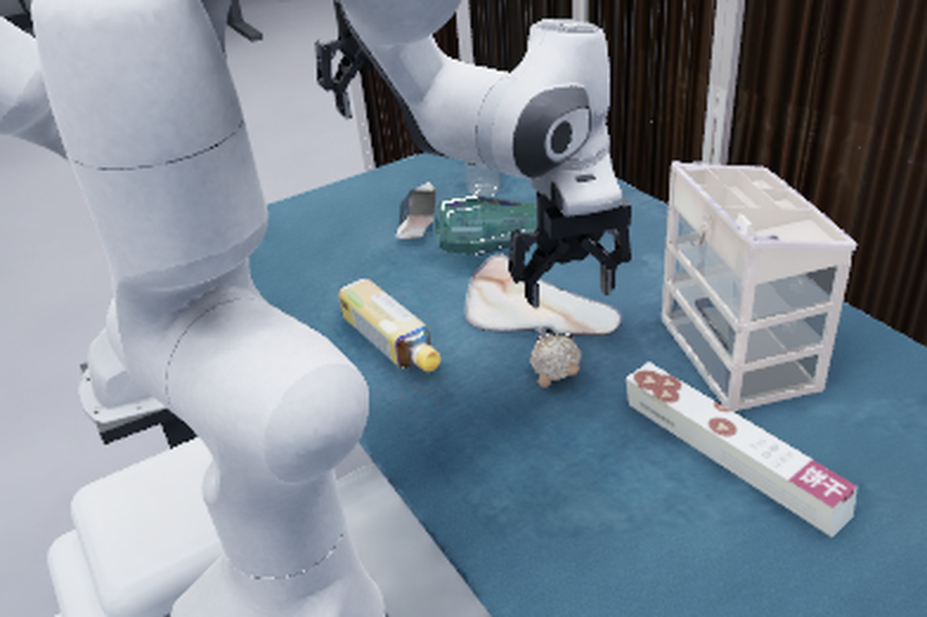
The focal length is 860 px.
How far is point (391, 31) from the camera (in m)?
0.670
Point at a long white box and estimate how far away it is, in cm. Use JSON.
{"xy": [658, 403], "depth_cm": 106.1}
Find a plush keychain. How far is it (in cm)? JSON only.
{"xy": [554, 358], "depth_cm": 113.4}
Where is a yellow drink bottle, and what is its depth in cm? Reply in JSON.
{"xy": [355, 299], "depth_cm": 125.6}
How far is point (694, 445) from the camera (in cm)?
104.3
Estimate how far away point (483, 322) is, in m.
1.274
